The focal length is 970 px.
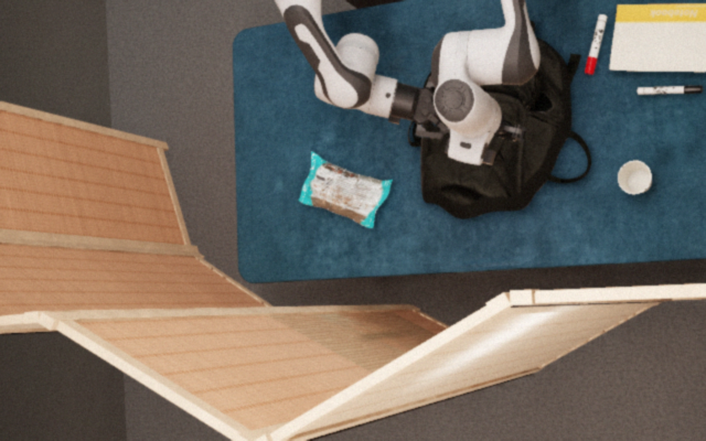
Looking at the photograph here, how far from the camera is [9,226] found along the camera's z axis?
2.714 meters

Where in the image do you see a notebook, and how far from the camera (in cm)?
(666,42), 220.7 cm

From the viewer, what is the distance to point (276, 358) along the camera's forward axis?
1937 mm

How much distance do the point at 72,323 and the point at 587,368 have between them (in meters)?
1.806

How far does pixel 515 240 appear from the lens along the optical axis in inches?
92.03

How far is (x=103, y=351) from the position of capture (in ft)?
5.132

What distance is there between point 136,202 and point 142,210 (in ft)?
0.122

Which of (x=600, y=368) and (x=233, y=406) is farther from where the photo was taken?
(x=600, y=368)

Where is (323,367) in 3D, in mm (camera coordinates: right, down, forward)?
(-61, 307, 2019)

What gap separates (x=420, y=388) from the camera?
1791 mm

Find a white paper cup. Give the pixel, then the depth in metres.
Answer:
(631, 182), 2.230 metres

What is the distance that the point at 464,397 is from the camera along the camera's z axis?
3103mm

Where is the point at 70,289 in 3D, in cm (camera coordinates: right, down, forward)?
(-74.9, 18.3, 256.5)

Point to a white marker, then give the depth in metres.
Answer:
(592, 63), 2.271 metres

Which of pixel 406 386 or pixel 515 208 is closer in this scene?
pixel 406 386

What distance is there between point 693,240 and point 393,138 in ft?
2.543

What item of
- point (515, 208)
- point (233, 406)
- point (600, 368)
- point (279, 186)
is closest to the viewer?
point (233, 406)

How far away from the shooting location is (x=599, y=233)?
225.7 centimetres

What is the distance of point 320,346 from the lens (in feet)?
7.146

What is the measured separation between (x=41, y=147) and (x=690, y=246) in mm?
1914
